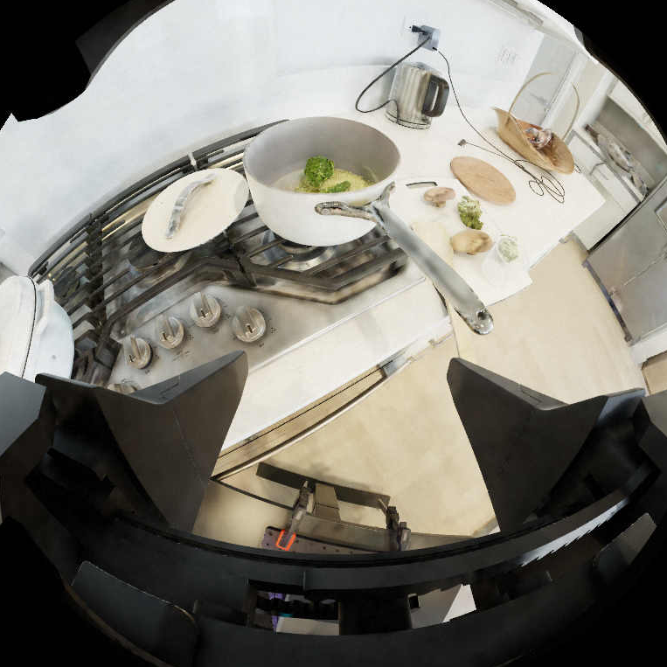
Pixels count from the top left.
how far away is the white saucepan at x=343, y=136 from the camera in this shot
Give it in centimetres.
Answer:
34.5 centimetres.
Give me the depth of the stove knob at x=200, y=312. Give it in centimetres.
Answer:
31.4 centimetres.
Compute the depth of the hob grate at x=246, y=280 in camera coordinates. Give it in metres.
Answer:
0.369 metres.
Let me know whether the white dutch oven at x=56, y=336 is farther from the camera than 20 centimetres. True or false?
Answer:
True.
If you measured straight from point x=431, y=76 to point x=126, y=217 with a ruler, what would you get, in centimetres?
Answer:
81.3 centimetres.
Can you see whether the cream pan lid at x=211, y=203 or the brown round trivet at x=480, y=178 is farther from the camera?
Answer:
The brown round trivet.
